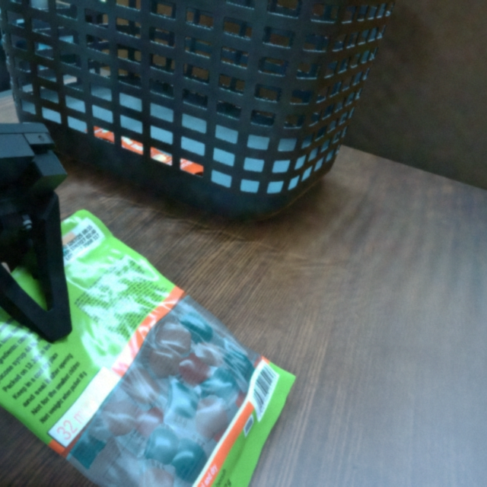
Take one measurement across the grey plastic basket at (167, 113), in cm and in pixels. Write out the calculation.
Physical size ≈ 39.9 cm
Opposite edges: (16, 110), (353, 110)
Apparent size = 353 - 16 = 337 px
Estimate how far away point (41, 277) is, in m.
0.273
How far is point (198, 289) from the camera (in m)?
0.418
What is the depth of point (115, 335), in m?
0.285
